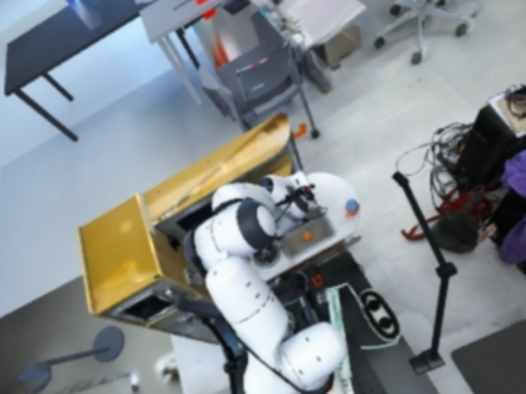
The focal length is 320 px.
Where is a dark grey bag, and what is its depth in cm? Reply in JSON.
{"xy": [463, 218], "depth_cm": 151.9}
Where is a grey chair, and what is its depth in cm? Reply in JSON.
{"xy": [245, 75], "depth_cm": 167.8}
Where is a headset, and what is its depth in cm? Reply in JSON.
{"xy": [383, 314], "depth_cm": 103.8}
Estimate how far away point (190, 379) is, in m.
1.938
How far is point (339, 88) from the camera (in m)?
2.487
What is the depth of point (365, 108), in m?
2.344
